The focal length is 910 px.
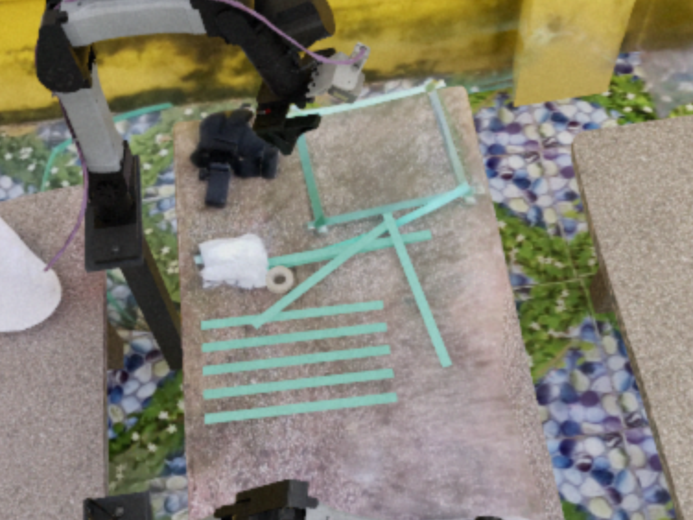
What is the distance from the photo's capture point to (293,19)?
3.829 ft

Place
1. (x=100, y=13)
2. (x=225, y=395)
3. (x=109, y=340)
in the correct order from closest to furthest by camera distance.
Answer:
(x=100, y=13) < (x=225, y=395) < (x=109, y=340)

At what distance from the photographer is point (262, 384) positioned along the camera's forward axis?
1.381 m

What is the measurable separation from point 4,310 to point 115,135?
20.19 inches

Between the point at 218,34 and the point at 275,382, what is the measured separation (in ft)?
1.724

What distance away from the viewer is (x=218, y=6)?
3.699 feet

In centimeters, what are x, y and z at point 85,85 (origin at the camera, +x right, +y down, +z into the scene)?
(-35.7, -23.8, 124.4)

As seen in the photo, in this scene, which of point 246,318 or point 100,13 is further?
point 246,318

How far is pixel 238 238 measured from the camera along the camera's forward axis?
150.6cm

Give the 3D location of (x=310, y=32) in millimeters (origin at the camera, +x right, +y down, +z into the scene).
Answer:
(-46, -292, 1173)

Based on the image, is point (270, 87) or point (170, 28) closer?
point (170, 28)

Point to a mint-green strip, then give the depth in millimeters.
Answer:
(373, 397), 1363 millimeters

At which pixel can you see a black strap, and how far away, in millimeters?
[240, 142], 1570 millimeters

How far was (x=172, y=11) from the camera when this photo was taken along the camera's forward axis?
3.742ft

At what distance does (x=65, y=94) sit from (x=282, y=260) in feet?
1.416

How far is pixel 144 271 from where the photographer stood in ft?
5.554

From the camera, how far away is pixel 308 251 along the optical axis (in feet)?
4.911

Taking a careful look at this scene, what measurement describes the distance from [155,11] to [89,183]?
38.6 cm

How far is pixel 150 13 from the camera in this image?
1.147 meters
